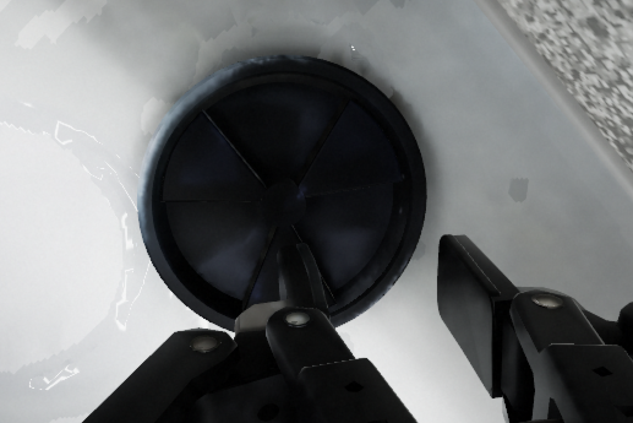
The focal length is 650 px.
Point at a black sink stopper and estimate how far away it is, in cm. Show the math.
Position in the image: (245, 152)
Endpoints: (137, 197), (425, 187)
Size in pixels = √((425 - 137)² + (197 - 187)²) = 288 px
Actual size ≈ 8.8 cm
Depth = focal length · actual size / size in pixels = 650 · 8.8 / 288 = 19.9 cm
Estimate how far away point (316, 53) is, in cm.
20.3
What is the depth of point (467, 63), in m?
0.205
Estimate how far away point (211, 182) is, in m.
0.198
